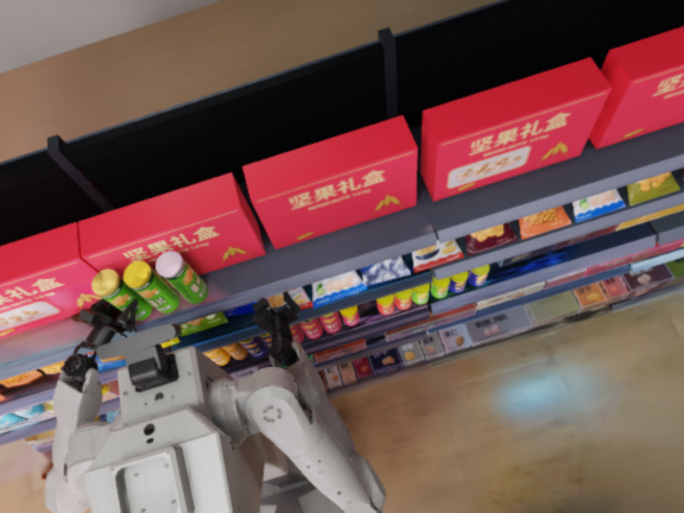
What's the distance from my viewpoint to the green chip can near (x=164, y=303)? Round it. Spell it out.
One hundred forty-nine centimetres.
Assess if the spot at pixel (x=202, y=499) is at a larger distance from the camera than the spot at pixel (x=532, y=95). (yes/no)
No.
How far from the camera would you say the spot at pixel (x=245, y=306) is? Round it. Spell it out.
One hundred eighty centimetres.
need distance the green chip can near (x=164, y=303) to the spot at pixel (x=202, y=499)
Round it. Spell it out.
Sixty-three centimetres.
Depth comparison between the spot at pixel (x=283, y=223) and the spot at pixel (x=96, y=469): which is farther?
The spot at pixel (x=283, y=223).
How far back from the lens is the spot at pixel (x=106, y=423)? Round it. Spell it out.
One hundred twenty-six centimetres.
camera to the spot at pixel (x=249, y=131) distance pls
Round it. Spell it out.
One hundred fifty-two centimetres.
